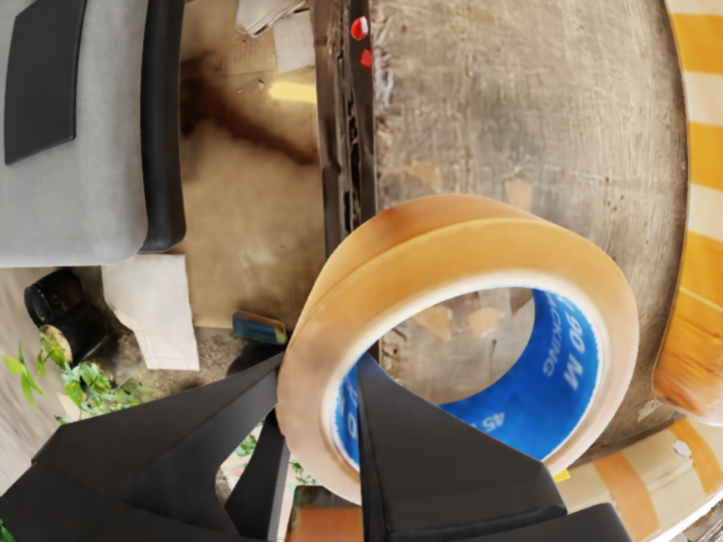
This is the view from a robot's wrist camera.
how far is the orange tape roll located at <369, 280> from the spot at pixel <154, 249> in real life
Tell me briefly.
Approximately 37.7 centimeters.
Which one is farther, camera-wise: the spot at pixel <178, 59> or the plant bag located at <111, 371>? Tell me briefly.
the plant bag located at <111, 371>
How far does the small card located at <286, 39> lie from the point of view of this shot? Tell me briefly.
35.5 centimeters or so.
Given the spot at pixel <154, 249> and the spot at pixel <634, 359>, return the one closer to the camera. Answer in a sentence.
It looks like the spot at pixel <634, 359> is nearer.
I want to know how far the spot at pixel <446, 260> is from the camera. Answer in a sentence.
I'd estimate 6.3 centimeters.
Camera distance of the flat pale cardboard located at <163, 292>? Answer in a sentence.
That's 46.6 centimeters.
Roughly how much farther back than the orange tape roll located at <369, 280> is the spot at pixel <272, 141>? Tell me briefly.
Looks like 33.8 centimeters.
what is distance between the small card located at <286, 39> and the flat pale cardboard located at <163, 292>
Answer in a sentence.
I get 42.4 centimeters.
